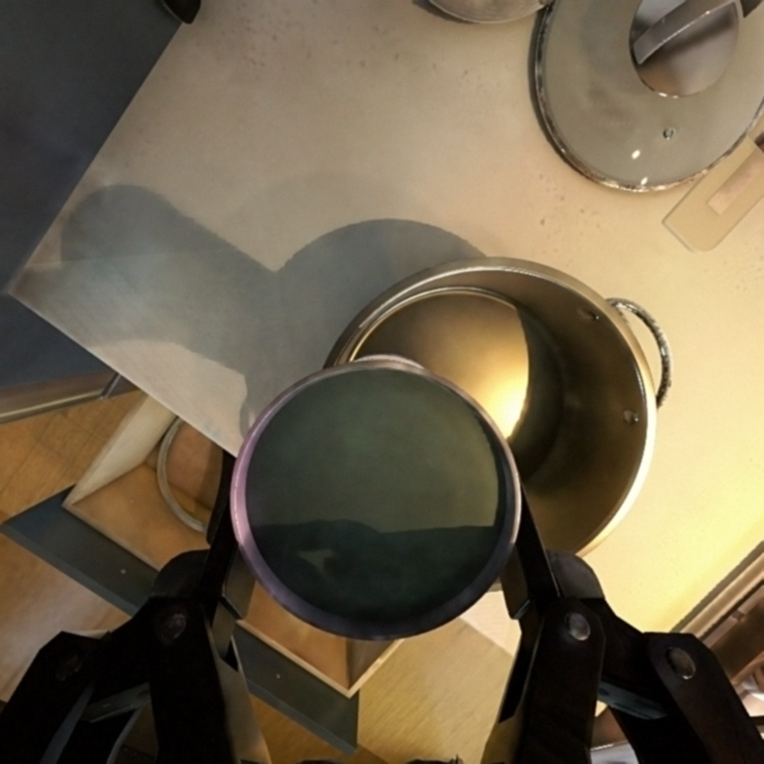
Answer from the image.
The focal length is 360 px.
**Question:** Am I to the right of the kitchen utensil seen at (741, 180), meaning I should slide left?
**Answer:** no

**Question:** How far away along the pointing direction is the kitchen utensil seen at (741, 180) from the gripper fingertips in meters?
**Answer:** around 0.237 metres

